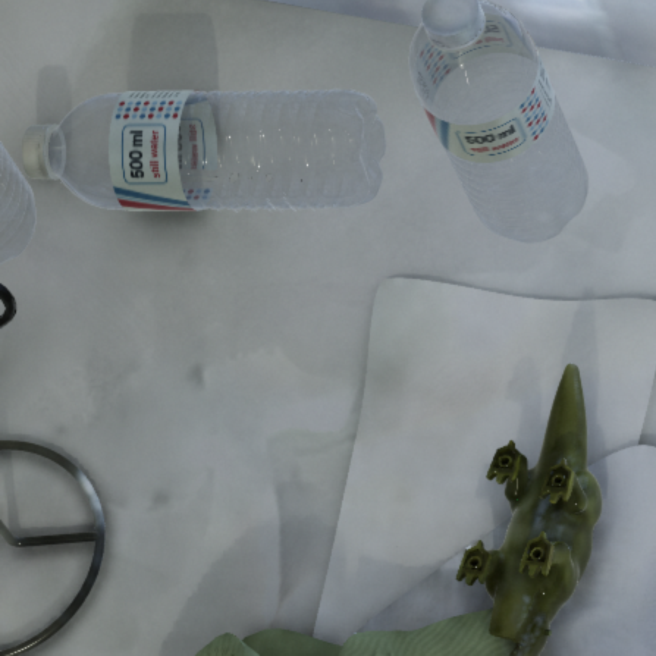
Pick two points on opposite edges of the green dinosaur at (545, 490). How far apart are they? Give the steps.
Actual span ≈ 14.1 cm
Edge pixels: (502, 638), (580, 375)
Span in pixels = √((580 − 502)² + (638 − 375)²) = 274 px
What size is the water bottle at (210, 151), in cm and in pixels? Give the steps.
Actual span ≈ 18.3 cm
Edge pixels: (44, 154), (385, 149)
Span in pixels = √((385 − 44)² + (154 − 149)²) = 341 px
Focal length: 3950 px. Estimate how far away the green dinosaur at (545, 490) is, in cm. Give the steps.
Depth = focal length × actual span ÷ span in pixels = 3950 × 14.1 ÷ 274 = 203.3 cm
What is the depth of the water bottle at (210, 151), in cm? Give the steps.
Depth = focal length × actual span ÷ span in pixels = 3950 × 18.3 ÷ 341 = 212.0 cm
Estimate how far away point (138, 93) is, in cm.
210.8
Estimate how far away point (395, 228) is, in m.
2.099
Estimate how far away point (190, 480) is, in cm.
205.4
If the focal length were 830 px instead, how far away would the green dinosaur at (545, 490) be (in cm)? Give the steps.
Depth = focal length × actual span ÷ span in pixels = 830 × 14.1 ÷ 274 = 42.7 cm
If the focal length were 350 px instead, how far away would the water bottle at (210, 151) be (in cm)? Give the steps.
Depth = focal length × actual span ÷ span in pixels = 350 × 18.3 ÷ 341 = 18.8 cm
